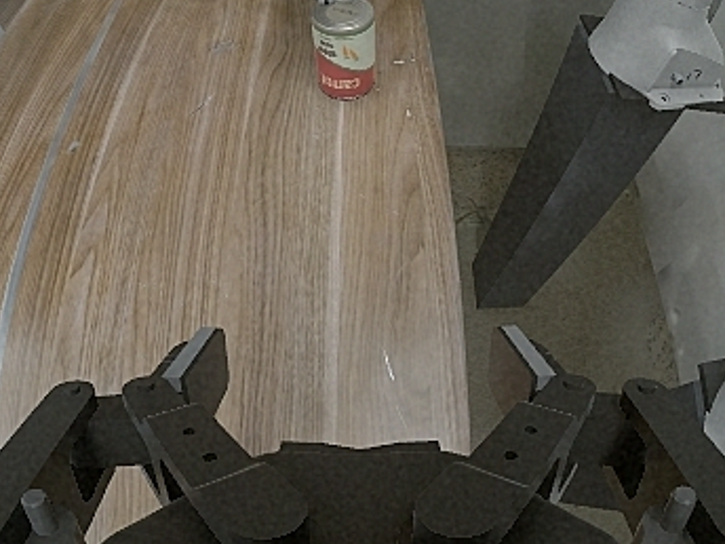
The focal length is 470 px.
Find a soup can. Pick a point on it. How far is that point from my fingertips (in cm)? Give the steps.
Where the fingertips would meet: at (358, 349), depth ≈ 15.2 cm
Soup can: at (348, 15), depth ≈ 44.0 cm
Forward = object depth - fingertip depth = 44.0 - 15.2 = 28.8 cm
Right of the fingertips ≈ -0.3 cm
Down from the fingertips ≈ -25.4 cm
Straight-line distance = sqrt(forward^2 + right^2 + down^2) = sqrt(28.8^2 + (-0.3)^2 + (-25.4)^2) = 38.4 cm
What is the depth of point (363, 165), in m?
0.477
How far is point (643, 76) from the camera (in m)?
0.495
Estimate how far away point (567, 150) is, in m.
0.666
